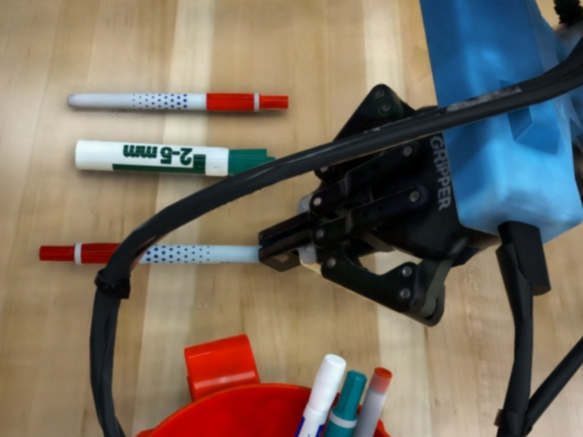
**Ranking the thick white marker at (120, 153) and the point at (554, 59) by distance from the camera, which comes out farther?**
the thick white marker at (120, 153)

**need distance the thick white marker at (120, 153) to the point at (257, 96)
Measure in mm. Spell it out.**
ninety-five millimetres

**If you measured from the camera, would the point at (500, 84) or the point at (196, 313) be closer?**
the point at (500, 84)

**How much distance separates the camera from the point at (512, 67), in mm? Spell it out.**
two hundred fifty-one millimetres

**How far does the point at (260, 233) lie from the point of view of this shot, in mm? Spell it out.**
four hundred ten millimetres

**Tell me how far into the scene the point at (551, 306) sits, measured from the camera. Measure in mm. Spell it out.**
four hundred forty-two millimetres

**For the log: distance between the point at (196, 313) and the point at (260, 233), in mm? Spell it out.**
fifty-nine millimetres

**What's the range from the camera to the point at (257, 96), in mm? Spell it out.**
four hundred seventy-seven millimetres

